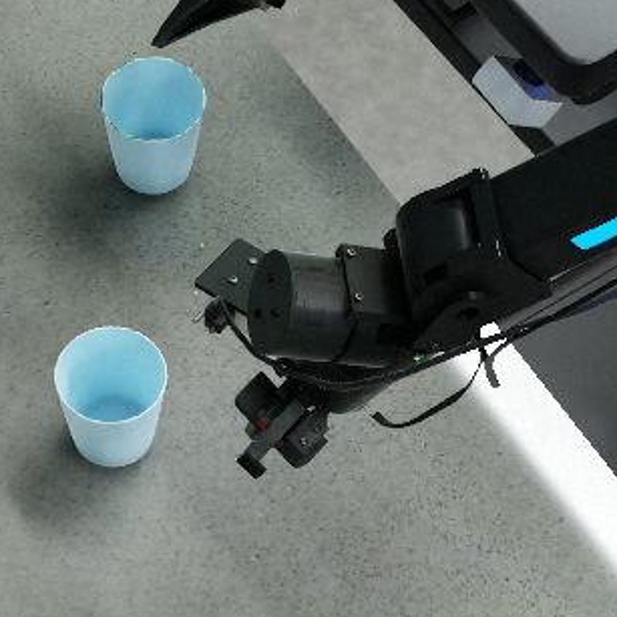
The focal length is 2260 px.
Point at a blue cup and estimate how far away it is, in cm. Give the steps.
Pixel: (147, 135)
Edge pixels: (152, 56), (152, 194)
Size in the image = 194 - 56 = 138 px
Actual size ≈ 10.5 cm
Depth = focal length × actual size / size in the image = 2260 × 10.5 / 138 = 172.0 cm
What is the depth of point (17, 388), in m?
1.673
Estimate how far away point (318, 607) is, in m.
1.583
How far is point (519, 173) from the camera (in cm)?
122.9
